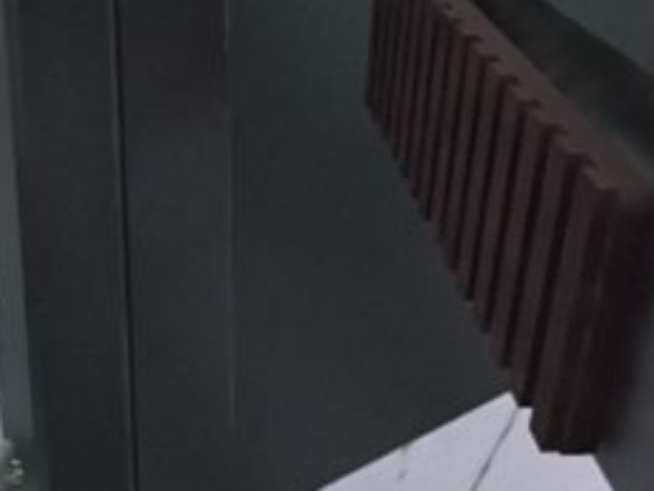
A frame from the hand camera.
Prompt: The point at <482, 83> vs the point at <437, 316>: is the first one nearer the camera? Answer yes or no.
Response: Yes.

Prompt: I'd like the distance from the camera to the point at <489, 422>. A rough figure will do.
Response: The depth is 53cm.

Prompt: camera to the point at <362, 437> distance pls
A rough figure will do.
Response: I'd estimate 20cm.

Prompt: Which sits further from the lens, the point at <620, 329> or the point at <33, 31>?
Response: The point at <33, 31> is deeper.

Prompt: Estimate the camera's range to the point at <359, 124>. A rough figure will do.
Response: The camera is 18cm from the point at <359, 124>.

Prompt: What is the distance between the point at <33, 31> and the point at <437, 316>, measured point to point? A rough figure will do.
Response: It's about 11cm.

